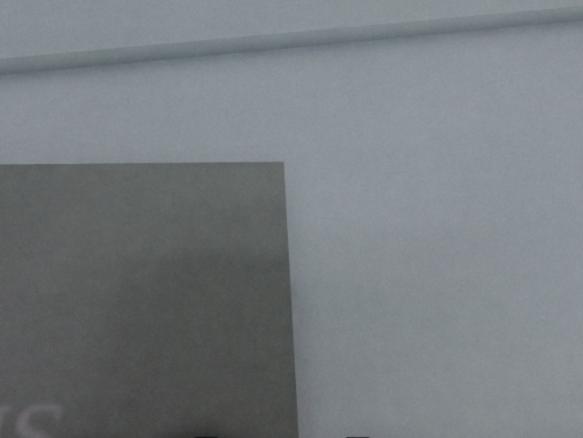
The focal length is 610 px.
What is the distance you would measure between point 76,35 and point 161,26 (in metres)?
0.032

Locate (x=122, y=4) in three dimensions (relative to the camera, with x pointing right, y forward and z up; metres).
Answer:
(-0.067, 0.237, 0.085)

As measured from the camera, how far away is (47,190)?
146 millimetres

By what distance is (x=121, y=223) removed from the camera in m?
0.141

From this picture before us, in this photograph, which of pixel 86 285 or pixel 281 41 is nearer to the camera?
pixel 86 285

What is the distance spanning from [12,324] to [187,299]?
0.119 ft

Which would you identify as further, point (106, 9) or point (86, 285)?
point (106, 9)

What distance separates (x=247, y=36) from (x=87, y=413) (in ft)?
0.515

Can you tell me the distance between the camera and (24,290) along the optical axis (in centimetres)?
13.0

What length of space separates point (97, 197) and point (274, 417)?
0.220 feet

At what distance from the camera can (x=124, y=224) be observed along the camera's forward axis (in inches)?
5.55

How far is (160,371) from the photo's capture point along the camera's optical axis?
12.1 centimetres

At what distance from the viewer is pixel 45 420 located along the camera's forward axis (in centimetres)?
11.5

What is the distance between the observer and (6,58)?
217 mm

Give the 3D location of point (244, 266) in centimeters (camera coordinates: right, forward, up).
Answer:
(-1.1, 13.6, -1.1)

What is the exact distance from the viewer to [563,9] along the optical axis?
0.248m

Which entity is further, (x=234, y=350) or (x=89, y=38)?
(x=89, y=38)

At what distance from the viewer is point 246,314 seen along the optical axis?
12.9cm

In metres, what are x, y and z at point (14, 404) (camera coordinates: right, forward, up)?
(-0.053, 0.116, -0.036)
